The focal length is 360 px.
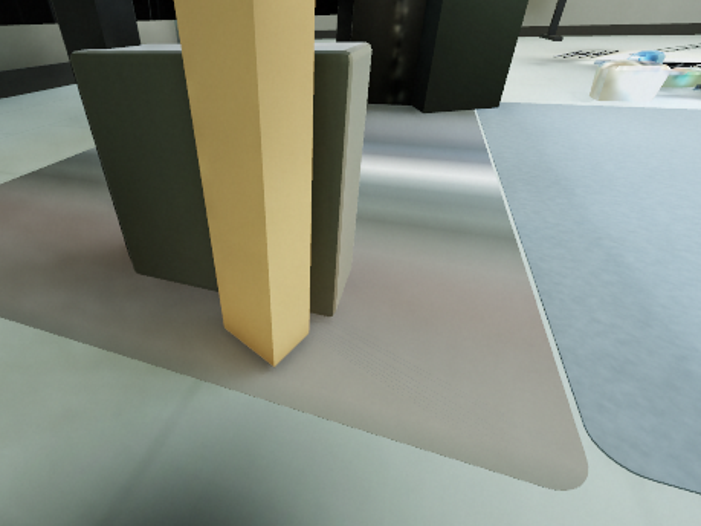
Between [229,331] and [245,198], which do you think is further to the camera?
[229,331]

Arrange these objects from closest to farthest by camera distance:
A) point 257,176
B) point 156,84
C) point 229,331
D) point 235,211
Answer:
point 257,176, point 235,211, point 156,84, point 229,331

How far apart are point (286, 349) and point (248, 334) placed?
37mm

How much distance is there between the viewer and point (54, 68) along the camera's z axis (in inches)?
56.26

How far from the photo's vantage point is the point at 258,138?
20.2 cm

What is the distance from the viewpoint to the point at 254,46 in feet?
0.57

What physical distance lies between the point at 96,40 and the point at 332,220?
26.4 centimetres

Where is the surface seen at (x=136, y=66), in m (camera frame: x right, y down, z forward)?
(-0.180, -0.163, 0.260)

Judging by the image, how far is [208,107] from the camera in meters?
0.21

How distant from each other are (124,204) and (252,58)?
0.830 feet

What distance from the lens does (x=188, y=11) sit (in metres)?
0.19

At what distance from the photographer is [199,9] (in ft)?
0.60

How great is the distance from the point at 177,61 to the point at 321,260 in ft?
0.66

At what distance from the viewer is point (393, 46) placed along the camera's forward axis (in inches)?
45.65

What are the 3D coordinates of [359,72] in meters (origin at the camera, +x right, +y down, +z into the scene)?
(-0.001, -0.147, 0.278)

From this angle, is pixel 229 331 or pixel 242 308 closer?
pixel 242 308

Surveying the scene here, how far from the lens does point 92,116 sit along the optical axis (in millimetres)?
290
